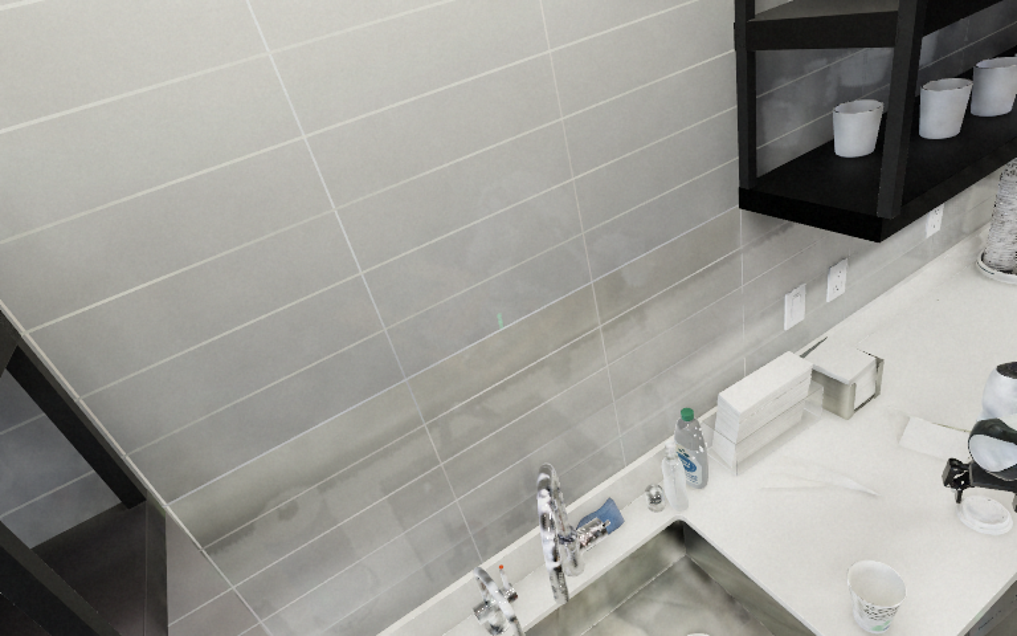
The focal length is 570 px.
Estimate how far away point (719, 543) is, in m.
1.258
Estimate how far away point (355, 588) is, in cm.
108.4
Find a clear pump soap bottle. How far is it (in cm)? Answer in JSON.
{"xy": [676, 478], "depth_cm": 129.9}
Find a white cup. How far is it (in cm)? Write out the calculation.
Pixel: (861, 131)
Edge pixels: (858, 100), (858, 156)
Size in the image = 156 - 100 = 56 px
Physical size ≈ 12.3 cm
Depth = focal length * physical size / size in the image = 570 * 12.3 / 56 = 125.2 cm
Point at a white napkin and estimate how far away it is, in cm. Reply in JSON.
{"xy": [910, 437], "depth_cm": 135.6}
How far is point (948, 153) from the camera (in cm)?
111.5
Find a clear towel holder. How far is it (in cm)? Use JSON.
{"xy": [743, 449], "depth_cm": 136.0}
